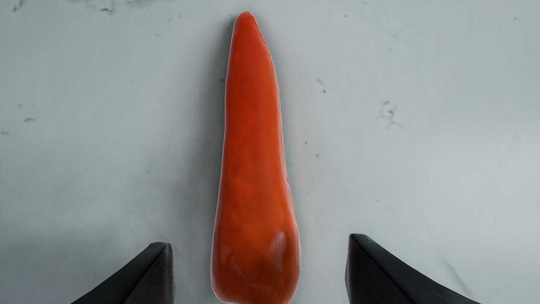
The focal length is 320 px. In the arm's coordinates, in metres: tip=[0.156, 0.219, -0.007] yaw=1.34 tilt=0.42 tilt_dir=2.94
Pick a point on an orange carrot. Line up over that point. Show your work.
Orange carrot: pixel (265, 247)
Spot straight below the gripper: (262, 251)
Gap right in the image: about 0.001 m
Gap up in the image: about 0.001 m
Image right, in the arm's axes = (cos(yaw), sin(yaw)) = (cos(1.34), sin(1.34)) = (0.229, 0.973)
Image up, in the arm's axes = (-sin(yaw), cos(yaw)) = (-0.973, 0.229)
Move = gap right * image right + gap up * image up = 0.001 * (0.229, 0.973) + 0.001 * (-0.973, 0.229) = (-0.001, 0.001) m
Goal = tip + move = (0.156, 0.219) + (-0.001, 0.001) = (0.155, 0.220) m
Length of the move = sqrt((-0.001)^2 + 0.001^2) = 0.001 m
Lined up already (within 0.02 m)? 0.001 < 0.02, so yes
